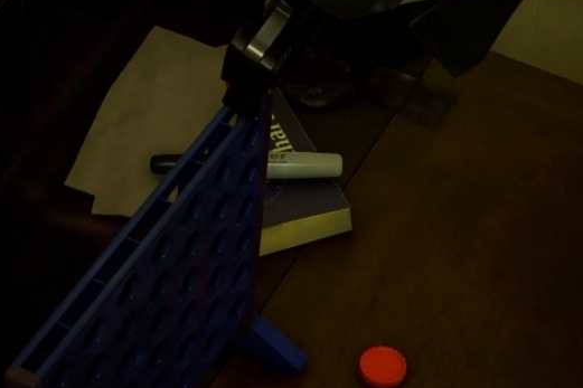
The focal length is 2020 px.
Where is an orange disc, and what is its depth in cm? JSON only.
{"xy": [372, 365], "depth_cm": 135.4}
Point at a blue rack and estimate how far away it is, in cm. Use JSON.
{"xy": [180, 267], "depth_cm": 116.9}
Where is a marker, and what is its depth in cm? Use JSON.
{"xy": [306, 166], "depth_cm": 143.4}
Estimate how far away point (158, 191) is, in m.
1.130
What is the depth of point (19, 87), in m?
1.515
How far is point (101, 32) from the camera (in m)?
1.598
